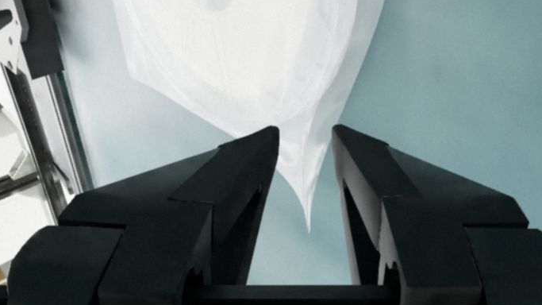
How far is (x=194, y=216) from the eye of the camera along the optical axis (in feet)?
0.30

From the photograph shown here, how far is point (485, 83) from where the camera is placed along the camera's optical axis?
0.564 feet

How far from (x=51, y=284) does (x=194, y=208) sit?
25 millimetres

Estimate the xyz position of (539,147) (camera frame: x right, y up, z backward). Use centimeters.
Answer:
(8.7, 0.2, -16.5)

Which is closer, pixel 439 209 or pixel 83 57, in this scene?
pixel 439 209

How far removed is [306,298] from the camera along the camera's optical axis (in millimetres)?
89

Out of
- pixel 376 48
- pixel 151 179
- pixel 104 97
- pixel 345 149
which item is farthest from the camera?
pixel 104 97

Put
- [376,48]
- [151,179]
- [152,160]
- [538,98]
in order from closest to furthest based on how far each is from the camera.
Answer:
[151,179]
[538,98]
[376,48]
[152,160]

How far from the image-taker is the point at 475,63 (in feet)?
0.56

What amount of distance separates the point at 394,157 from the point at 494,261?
0.05 m

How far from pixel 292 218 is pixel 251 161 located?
0.18 m

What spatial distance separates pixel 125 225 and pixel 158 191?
0.01 meters

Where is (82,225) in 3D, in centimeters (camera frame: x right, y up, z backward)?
(-3.1, -1.2, -9.1)

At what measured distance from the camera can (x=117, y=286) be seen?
0.08 meters

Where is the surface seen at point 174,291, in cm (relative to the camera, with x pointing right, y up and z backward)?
(-1.4, -2.0, -7.8)

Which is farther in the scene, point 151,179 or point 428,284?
point 151,179

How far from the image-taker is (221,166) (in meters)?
0.12

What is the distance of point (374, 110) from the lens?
0.22 meters

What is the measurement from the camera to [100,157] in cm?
54.1

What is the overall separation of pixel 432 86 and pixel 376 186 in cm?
10.2

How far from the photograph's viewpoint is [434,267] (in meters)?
0.08

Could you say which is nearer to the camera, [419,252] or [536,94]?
[419,252]
